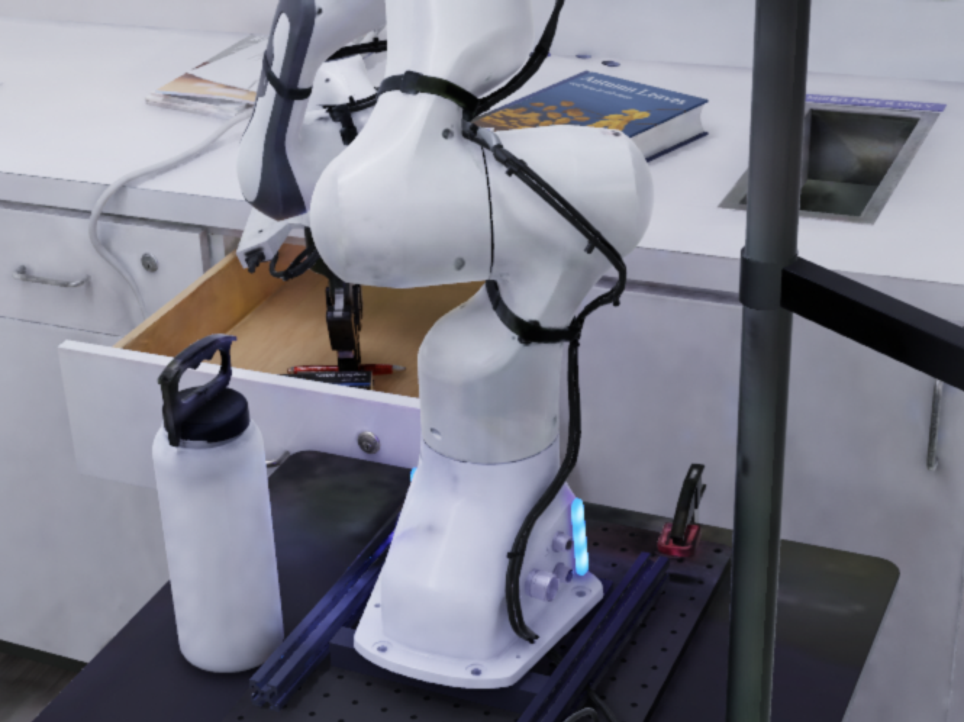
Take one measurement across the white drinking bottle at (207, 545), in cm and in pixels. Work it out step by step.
Actual span: about 8.7 cm
Endpoints: (166, 550), (273, 538)
Span in pixels = sqrt((273 - 166)^2 + (550 - 538)^2) = 108 px
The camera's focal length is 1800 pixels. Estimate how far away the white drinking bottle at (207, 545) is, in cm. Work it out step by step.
Depth = focal length * actual span / span in pixels = 1800 * 8.7 / 108 = 145.0 cm
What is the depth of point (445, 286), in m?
2.208
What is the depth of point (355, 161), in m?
1.321
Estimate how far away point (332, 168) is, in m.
1.330
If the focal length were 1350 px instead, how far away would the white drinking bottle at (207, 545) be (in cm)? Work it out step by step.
Depth = focal length * actual span / span in pixels = 1350 * 8.7 / 108 = 108.7 cm
